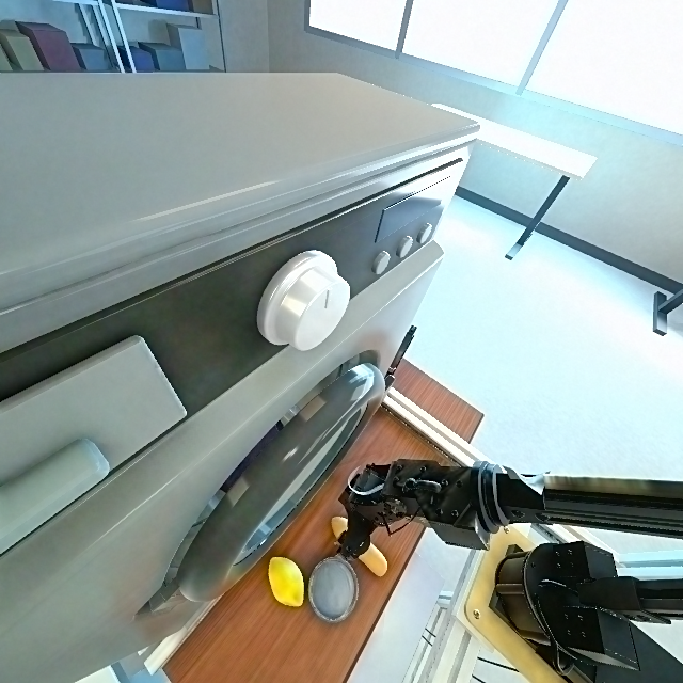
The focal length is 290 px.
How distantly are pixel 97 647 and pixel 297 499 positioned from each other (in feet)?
0.671

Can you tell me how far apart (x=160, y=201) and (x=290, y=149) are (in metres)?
0.062

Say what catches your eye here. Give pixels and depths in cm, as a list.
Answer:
- white washing machine dial (320,299): 12.1 cm
- yellow lemon (290,587): 36.6 cm
- washing machine door (306,454): 18.7 cm
- bread (376,561): 40.3 cm
- grey washing machine soap drawer (105,400): 8.4 cm

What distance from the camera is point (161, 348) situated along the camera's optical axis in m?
0.094

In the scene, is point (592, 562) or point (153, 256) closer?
point (153, 256)

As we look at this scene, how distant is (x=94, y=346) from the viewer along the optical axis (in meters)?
0.077

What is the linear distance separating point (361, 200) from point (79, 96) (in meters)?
0.124

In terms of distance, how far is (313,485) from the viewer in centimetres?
36.7

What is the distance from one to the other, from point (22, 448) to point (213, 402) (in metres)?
0.072

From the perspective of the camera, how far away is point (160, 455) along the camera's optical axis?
0.411ft

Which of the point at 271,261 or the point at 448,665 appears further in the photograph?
the point at 448,665

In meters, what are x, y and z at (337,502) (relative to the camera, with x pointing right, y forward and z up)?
(-0.006, 0.472, -0.266)

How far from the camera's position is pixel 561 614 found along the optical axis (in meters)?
0.302

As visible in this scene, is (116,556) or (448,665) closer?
(116,556)

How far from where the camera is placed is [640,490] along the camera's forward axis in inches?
6.33

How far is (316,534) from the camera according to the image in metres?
0.440

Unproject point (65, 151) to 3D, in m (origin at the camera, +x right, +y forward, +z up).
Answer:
(-0.083, 0.086, 0.058)

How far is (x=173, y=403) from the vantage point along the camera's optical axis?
108 mm
